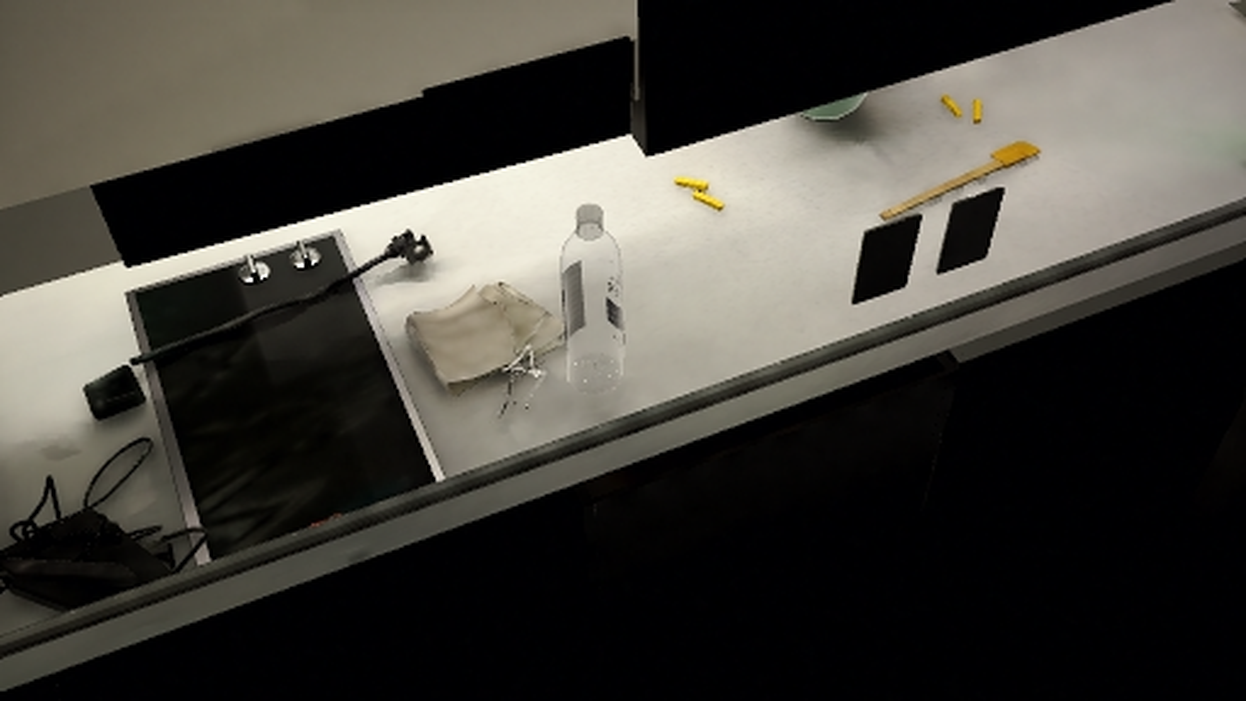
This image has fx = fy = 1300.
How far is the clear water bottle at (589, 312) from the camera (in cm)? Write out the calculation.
Real size ≈ 6.9 cm
Edge pixels: (564, 312), (622, 312)
Size in the image = 622 - 564 = 58 px
Distance = focal length × real size / size in the image = 1300 × 6.9 / 58 = 154.7 cm
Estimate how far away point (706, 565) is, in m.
1.812
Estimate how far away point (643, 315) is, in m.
1.748
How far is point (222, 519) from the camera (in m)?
1.537
